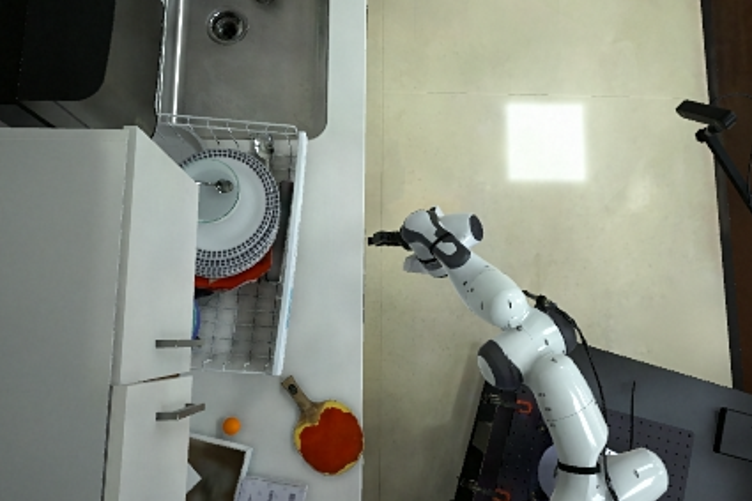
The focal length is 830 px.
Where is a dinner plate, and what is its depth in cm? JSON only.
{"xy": [276, 208], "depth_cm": 195.1}
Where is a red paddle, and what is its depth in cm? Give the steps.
Pixel: (329, 420)
Opposite edges: (294, 429), (355, 417)
Apparent size = √((355 - 294)² + (429 - 417)²) = 62 px
Real size ≈ 14.5 cm
Depth = focal length · real size / apparent size = 830 · 14.5 / 62 = 194.1 cm
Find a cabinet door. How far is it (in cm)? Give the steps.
Pixel: (163, 254)
Opposite edges: (156, 378), (168, 156)
Apparent size = √((168 - 156)² + (378 - 156)²) = 222 px
Real size ≈ 34.3 cm
Depth = focal length · real size / apparent size = 830 · 34.3 / 222 = 128.2 cm
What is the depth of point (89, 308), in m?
1.067
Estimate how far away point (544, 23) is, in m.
3.161
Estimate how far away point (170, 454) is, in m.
1.321
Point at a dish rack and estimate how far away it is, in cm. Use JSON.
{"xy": [174, 135], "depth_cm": 204.3}
